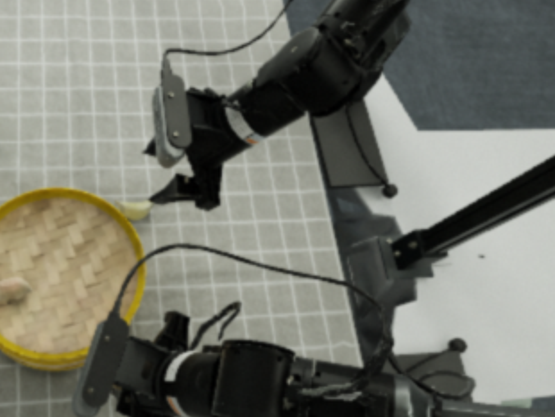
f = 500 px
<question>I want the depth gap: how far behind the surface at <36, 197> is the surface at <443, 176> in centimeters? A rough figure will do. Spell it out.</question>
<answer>Thirty-seven centimetres.</answer>
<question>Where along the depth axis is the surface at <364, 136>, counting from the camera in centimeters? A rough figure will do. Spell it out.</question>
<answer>Ninety-one centimetres.</answer>
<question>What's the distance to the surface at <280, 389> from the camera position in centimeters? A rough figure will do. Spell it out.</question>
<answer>Thirty-four centimetres.</answer>
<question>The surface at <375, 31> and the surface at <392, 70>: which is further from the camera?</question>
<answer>The surface at <392, 70>.</answer>
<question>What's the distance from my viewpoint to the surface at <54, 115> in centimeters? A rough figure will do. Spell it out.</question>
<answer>Seventy-three centimetres.</answer>
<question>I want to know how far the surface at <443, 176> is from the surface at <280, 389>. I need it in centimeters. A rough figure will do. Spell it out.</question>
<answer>Sixty-nine centimetres.</answer>
